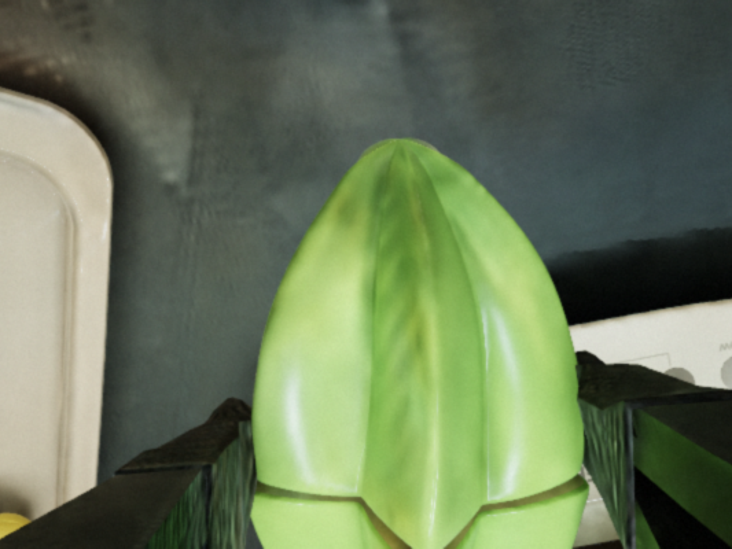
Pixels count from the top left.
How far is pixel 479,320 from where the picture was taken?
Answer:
Approx. 13.1 cm
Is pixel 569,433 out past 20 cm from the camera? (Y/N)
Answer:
N
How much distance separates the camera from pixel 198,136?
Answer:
Approx. 21.6 cm
